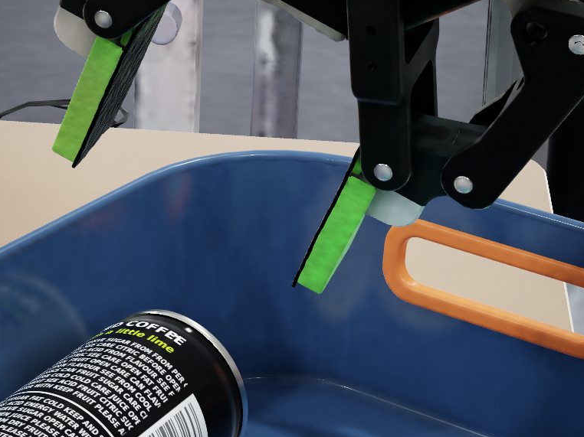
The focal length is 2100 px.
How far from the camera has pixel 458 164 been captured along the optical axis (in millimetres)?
485

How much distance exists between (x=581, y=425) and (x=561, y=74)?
0.656 ft

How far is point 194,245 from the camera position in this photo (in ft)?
2.18

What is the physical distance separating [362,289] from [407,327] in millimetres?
19

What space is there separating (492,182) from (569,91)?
1.24 inches

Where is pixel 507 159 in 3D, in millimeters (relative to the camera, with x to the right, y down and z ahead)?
(49, -13, 480)

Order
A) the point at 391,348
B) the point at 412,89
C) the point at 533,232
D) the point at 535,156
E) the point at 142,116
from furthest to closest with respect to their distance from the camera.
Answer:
the point at 535,156
the point at 142,116
the point at 391,348
the point at 533,232
the point at 412,89

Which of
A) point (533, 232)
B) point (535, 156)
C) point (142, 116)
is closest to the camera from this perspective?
point (533, 232)

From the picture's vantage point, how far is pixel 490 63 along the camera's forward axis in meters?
1.79

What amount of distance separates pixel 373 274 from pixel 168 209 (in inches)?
2.71

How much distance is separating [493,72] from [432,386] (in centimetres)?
115.3

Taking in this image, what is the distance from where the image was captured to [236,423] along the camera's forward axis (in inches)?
24.11

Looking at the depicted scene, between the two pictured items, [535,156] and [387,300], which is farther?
[535,156]

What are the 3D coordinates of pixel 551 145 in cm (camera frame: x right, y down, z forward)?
(23.6, -6.6, 190.7)

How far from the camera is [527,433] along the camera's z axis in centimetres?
64.9

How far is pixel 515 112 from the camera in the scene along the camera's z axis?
1.550 feet

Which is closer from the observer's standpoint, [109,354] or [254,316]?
[109,354]

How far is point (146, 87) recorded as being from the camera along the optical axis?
1677 mm

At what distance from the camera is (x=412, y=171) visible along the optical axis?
0.49 meters

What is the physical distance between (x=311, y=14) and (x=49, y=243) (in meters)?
0.16

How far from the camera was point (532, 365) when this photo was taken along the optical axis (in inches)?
25.27

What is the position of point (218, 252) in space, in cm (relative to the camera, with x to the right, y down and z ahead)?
(-2.3, 1.1, 66.9)

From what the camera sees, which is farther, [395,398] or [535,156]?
[535,156]
